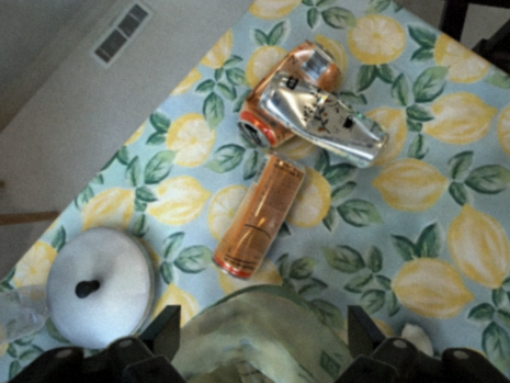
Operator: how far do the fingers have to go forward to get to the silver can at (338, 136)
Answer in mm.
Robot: 169mm
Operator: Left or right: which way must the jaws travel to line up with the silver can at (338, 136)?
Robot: Right
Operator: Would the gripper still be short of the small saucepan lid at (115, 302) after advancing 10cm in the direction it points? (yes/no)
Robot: Yes
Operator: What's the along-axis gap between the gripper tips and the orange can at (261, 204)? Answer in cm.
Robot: 17.8cm
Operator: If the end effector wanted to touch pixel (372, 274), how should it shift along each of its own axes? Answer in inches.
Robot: 5.1in to the right / 1.5in down / 8.2in forward
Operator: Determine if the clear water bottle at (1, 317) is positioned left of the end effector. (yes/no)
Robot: Yes
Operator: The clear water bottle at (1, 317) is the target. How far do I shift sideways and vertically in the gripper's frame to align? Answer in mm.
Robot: 306mm to the left / 80mm down
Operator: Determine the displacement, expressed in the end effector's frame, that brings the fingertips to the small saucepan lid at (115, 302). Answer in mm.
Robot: 194mm to the left / 78mm down / 226mm forward
